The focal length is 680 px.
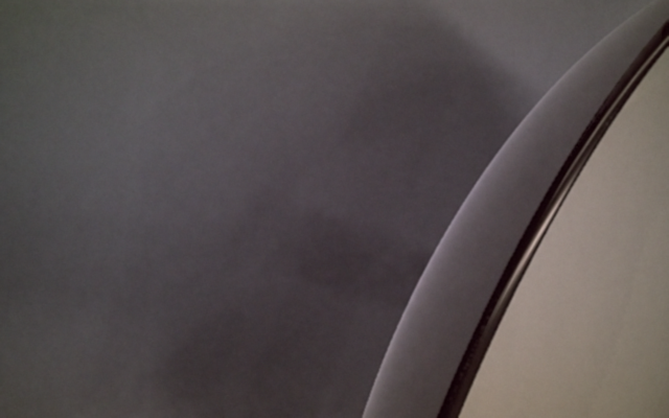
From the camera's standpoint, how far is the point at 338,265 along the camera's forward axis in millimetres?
168

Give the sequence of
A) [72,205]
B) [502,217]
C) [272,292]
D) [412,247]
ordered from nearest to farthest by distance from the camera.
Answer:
1. [502,217]
2. [72,205]
3. [272,292]
4. [412,247]

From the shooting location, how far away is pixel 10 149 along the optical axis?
11.4 centimetres

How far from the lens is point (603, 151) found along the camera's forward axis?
0.410 ft

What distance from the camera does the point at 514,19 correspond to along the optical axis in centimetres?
18.2

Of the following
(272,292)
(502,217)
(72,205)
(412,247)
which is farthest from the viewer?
(412,247)

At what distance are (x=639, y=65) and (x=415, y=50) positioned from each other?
0.095 meters

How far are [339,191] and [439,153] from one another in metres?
0.034

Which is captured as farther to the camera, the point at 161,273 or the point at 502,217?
the point at 161,273

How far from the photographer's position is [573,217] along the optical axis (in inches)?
4.94

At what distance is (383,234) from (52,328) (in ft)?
0.270

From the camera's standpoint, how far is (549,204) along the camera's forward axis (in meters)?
0.067

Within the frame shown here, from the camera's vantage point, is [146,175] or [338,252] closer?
[146,175]

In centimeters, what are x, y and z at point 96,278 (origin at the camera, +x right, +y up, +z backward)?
(-4.6, -1.3, -13.0)

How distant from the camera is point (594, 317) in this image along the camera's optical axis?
14.4 centimetres

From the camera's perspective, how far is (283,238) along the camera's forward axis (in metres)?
0.155

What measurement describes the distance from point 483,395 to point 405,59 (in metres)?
0.081

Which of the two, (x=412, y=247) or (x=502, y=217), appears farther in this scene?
(x=412, y=247)

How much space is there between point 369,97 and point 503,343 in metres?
0.067

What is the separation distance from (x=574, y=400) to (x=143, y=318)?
0.309 feet

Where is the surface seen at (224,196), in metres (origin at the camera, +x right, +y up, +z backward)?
(-0.023, 0.003, -0.142)

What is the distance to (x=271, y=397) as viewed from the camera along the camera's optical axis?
6.58 inches

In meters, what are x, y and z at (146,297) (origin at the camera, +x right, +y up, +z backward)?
(-0.038, -0.018, -0.138)
